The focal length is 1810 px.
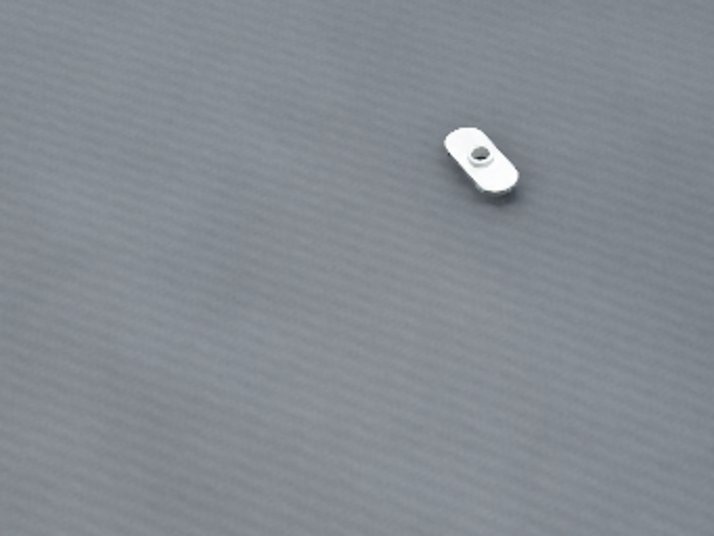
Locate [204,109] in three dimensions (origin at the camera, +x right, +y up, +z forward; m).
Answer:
(-0.040, 0.042, 0.480)

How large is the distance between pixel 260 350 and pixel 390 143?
0.070 m

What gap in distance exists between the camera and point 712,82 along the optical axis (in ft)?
1.548

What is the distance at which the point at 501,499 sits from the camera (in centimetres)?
40.3

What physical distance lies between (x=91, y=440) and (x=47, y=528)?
0.024 meters

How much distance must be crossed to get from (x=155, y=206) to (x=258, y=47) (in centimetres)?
5.9

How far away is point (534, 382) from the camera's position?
42.0 centimetres

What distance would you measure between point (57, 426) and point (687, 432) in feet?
0.480

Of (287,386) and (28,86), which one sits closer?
(287,386)

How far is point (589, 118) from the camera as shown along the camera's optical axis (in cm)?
46.8

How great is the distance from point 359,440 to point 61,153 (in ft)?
0.387

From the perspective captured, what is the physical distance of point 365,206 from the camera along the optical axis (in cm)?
45.7

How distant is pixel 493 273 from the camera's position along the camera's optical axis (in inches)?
17.35

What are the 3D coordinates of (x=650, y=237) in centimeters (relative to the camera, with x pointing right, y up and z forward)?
(7.2, 0.7, 44.2)

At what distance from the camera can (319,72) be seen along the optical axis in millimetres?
486

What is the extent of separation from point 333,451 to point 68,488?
0.061m

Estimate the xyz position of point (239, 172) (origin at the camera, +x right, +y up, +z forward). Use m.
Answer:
(-0.030, 0.024, 0.466)

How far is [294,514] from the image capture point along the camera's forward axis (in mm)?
407

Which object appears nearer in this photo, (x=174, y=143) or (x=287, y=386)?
(x=287, y=386)

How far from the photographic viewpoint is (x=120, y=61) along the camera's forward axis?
1.611 feet
